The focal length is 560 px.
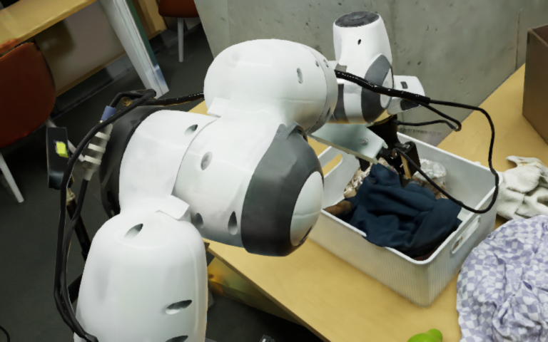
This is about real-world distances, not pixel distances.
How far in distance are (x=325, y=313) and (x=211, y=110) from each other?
78.3 cm

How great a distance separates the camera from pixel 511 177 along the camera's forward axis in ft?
4.11

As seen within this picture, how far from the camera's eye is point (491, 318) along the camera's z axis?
1080mm

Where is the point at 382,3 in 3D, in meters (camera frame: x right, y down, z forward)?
(0.220, -0.340, 1.142)

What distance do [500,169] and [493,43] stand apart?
0.36m

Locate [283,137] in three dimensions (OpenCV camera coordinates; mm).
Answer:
(8, -29, 485)

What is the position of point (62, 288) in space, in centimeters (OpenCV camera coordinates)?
(-16.9, 9.4, 45.1)

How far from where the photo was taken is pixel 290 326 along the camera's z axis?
2.07 metres

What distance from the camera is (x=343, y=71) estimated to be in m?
0.82

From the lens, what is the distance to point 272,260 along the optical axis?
134.1 cm

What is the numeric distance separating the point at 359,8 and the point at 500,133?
566mm

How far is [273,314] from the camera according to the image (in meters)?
2.12

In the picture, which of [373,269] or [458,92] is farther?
[458,92]

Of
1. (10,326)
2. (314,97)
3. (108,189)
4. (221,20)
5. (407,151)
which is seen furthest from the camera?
(10,326)

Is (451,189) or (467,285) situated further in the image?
(451,189)

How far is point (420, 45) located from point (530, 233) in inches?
18.49

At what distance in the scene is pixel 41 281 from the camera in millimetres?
2531

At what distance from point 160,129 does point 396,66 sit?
84.8cm

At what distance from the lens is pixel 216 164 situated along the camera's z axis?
47.0 centimetres

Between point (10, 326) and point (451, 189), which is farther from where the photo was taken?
point (10, 326)

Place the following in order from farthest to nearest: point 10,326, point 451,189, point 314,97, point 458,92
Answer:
point 10,326
point 458,92
point 451,189
point 314,97

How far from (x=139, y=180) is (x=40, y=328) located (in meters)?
2.12

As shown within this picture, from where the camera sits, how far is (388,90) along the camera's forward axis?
0.77 meters
